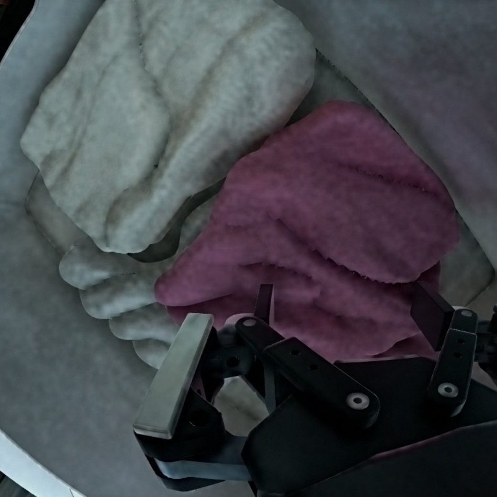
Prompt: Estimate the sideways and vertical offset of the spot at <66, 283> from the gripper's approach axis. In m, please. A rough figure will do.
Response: 0.22m to the left, 0.02m down

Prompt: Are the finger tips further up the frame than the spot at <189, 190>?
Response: no

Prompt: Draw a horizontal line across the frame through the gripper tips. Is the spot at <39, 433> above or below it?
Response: below

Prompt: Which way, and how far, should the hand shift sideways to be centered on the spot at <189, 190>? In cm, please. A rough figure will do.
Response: 9cm to the left

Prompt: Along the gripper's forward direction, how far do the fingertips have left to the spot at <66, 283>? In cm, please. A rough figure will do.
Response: 4cm

